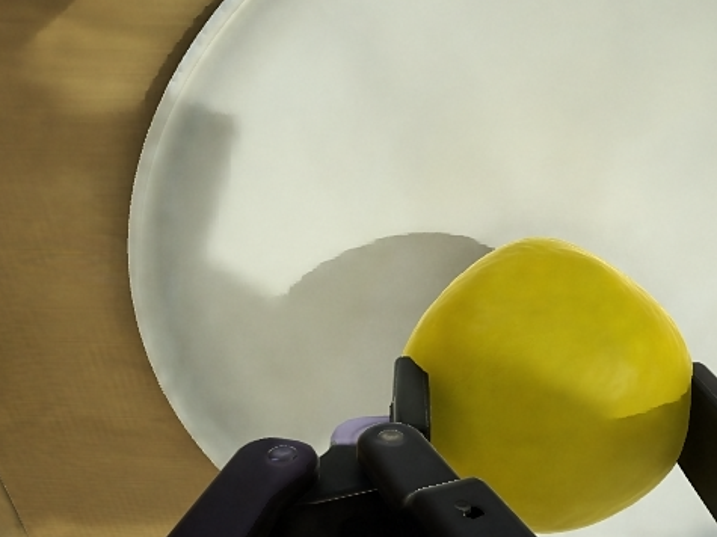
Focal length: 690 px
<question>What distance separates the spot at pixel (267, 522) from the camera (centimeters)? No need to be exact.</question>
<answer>About 10 centimeters from the camera.</answer>
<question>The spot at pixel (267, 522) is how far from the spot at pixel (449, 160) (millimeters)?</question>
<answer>Around 123 millimeters, point to point.</answer>
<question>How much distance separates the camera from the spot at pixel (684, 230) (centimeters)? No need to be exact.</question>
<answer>20 centimeters.</answer>
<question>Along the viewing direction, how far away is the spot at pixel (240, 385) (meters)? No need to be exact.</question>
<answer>Around 0.25 meters.</answer>
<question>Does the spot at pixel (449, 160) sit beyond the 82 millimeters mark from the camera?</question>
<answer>Yes.</answer>
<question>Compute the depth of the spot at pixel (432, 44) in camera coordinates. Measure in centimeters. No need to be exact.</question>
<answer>18 centimeters.</answer>
